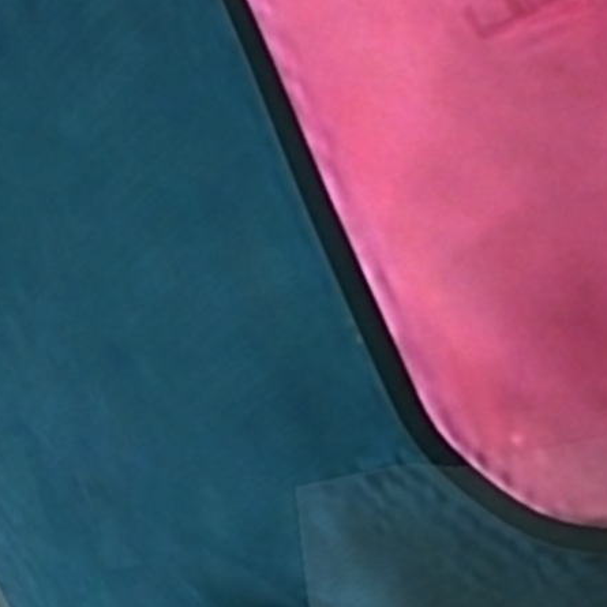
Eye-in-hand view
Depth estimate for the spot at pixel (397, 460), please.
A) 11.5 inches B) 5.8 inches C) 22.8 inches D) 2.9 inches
B
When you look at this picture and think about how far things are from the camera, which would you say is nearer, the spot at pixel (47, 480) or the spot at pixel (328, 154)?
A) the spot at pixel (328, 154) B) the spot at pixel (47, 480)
A
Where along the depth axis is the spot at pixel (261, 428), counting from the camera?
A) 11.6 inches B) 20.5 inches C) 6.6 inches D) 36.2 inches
C
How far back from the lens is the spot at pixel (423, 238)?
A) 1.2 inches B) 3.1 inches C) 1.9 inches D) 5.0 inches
D
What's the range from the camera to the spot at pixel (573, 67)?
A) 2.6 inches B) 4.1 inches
B
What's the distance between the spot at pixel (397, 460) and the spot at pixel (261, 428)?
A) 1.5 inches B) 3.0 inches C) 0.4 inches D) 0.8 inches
A
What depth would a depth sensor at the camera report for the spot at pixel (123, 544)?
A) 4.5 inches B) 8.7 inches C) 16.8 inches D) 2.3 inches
B
